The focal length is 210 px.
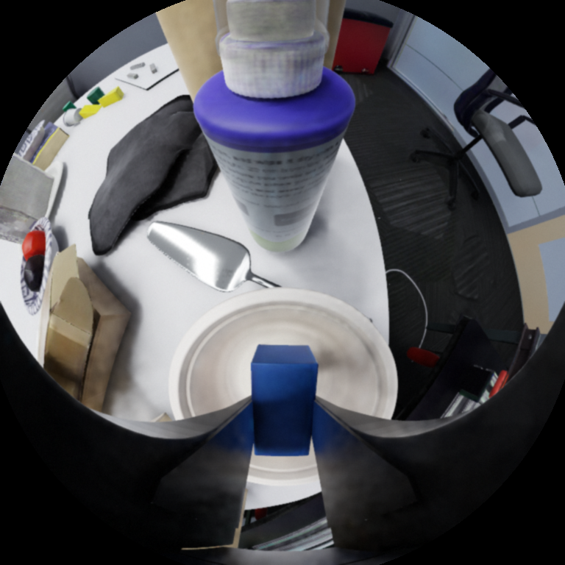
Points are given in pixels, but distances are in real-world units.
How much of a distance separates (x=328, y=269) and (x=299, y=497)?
280 mm

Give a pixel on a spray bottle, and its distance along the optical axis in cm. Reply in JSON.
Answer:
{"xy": [285, 174], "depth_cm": 5.9}

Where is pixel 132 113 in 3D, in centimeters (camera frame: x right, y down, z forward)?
(-25.4, -28.6, 19.6)

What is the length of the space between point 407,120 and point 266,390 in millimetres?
1867

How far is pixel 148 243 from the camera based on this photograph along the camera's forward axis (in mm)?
178

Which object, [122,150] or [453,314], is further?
[453,314]

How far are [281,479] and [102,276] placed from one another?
269 millimetres

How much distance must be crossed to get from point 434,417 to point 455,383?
0.157 feet

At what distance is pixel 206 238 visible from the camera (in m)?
0.171

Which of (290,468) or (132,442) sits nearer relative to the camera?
(132,442)

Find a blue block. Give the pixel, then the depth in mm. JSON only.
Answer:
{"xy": [280, 386], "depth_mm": 81}

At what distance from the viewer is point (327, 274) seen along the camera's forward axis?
17.6 cm

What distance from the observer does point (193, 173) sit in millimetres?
176

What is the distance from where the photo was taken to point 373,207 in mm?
948

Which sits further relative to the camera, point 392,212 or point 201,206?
point 392,212

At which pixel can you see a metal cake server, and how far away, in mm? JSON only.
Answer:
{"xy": [213, 264], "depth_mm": 172}

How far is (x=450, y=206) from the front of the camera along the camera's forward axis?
3.073 feet

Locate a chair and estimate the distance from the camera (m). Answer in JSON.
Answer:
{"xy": [453, 162], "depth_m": 0.852}

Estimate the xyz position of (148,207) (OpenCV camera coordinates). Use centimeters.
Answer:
(-13.9, -7.9, 17.4)

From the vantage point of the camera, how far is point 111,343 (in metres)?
0.154

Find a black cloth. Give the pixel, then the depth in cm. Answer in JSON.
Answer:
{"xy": [154, 152], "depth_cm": 15.1}

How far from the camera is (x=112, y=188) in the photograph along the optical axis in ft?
0.498
